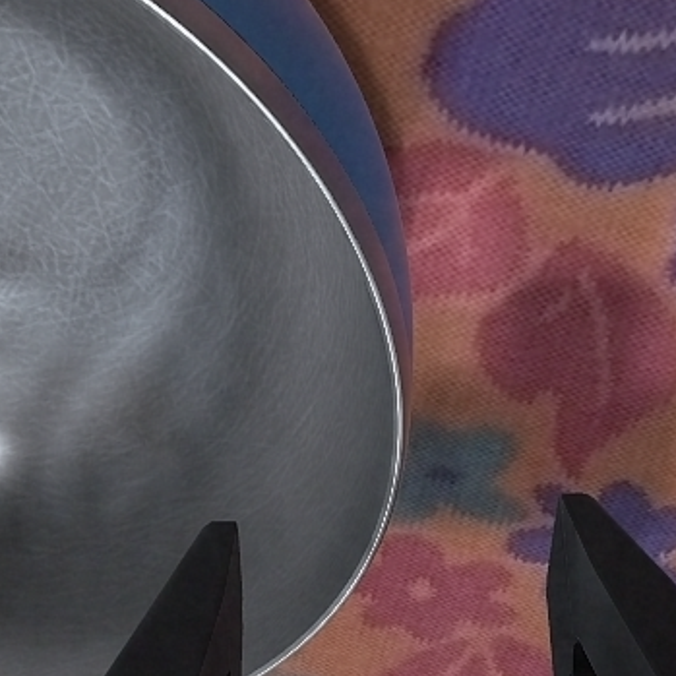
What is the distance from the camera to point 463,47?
0.18 meters

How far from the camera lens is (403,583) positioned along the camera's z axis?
249 mm

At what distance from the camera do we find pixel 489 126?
0.19 metres

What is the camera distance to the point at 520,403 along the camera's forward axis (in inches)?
8.65

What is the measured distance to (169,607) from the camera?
10.9 centimetres

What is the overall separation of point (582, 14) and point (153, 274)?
7.2 centimetres

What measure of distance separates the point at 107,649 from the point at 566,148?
0.10m

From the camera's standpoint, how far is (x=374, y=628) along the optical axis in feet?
0.84

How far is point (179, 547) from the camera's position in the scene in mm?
190

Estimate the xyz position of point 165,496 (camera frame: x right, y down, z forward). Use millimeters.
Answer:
(-26, 24, 195)

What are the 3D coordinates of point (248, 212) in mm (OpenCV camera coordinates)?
(-12, -18, 181)

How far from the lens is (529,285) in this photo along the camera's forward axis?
205 millimetres

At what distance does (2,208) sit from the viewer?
0.19 metres

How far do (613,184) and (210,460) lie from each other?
73 millimetres

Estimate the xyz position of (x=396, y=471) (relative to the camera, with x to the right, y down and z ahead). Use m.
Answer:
(0.006, 0.015, 0.141)
